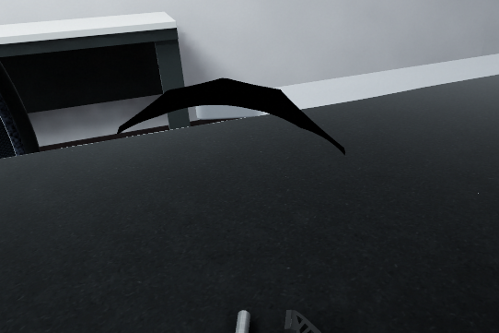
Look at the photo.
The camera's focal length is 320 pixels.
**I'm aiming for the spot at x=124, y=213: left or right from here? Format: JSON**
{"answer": "left"}

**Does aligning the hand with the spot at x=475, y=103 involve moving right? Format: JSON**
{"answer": true}

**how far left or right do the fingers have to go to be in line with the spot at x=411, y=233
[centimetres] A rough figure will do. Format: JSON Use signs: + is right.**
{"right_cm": 8}

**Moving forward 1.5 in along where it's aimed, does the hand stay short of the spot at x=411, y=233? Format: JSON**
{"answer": true}

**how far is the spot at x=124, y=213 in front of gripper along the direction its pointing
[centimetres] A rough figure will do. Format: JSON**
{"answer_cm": 9}

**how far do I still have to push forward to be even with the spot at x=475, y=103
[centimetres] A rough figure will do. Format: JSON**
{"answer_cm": 22}

